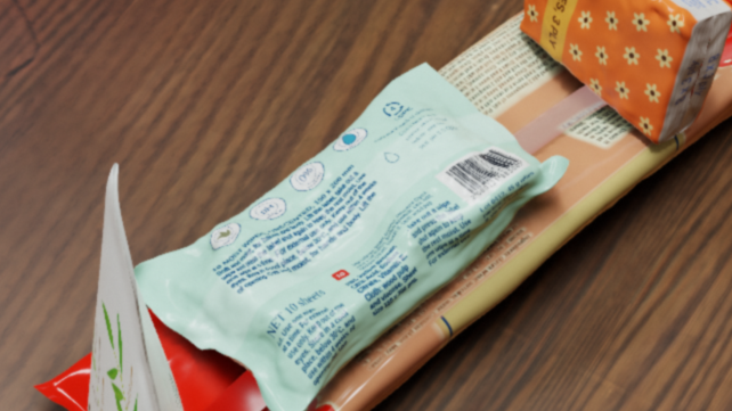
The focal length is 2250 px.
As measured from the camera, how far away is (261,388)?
2.248 feet

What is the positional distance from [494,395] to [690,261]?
86 mm

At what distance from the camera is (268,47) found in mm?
820

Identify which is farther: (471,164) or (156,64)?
(156,64)

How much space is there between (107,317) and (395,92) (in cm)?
23.5

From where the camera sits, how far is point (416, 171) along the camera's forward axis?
71.4 centimetres

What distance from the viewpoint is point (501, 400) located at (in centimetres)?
73.2

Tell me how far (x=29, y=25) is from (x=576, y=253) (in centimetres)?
22.0

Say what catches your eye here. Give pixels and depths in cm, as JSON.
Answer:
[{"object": "green wet wipes packet", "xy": [457, 188], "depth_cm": 70.5}]

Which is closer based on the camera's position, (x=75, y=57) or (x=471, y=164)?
(x=471, y=164)

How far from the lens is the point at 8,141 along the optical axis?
79.5 cm

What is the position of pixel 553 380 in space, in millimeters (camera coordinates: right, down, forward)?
(61, 57, 736)

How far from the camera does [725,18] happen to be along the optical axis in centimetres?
71.9

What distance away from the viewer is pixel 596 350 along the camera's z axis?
74.2 cm

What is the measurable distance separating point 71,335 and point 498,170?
0.15 m

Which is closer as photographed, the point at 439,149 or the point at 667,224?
the point at 439,149

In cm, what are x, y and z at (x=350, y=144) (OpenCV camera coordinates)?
(-0.5, -2.0, 73.5)

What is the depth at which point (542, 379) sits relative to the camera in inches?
28.98
